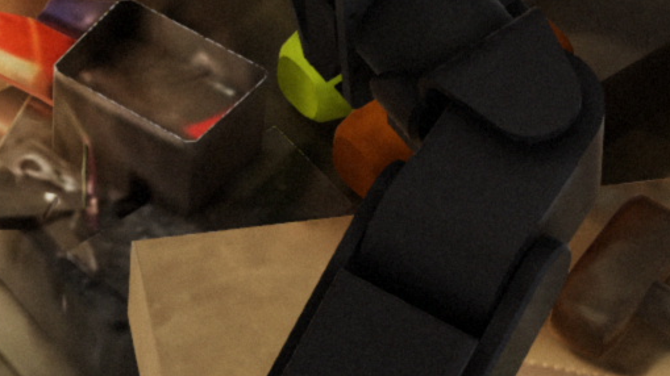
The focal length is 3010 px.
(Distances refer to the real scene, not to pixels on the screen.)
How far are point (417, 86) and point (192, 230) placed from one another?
77.1 cm

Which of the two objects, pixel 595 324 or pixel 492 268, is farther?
pixel 595 324

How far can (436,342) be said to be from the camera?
3.756ft

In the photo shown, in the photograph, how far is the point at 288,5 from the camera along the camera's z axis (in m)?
2.087

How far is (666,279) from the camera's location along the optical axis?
1.657m

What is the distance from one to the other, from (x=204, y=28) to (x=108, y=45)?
0.343 ft

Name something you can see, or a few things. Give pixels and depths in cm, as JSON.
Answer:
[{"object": "red-orange packet", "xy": [29, 66], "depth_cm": 197.7}, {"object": "hammer", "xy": [639, 289], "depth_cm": 160.5}, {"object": "small open box", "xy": [171, 133], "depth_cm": 190.1}]

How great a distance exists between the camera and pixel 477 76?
117.6cm

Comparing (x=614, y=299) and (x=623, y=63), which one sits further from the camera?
(x=623, y=63)

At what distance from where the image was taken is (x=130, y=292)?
5.482ft

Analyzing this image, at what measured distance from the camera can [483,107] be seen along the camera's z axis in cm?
116.9

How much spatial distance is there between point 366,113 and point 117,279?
0.194 meters

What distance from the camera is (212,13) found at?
207.6cm

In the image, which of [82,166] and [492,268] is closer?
[492,268]

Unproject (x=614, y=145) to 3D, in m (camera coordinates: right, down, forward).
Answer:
(0.197, -0.030, 2.140)

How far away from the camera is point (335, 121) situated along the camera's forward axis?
6.646ft

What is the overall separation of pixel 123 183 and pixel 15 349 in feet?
0.437

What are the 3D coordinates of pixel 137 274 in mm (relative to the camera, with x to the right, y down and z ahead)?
(-107, 47, 1633)
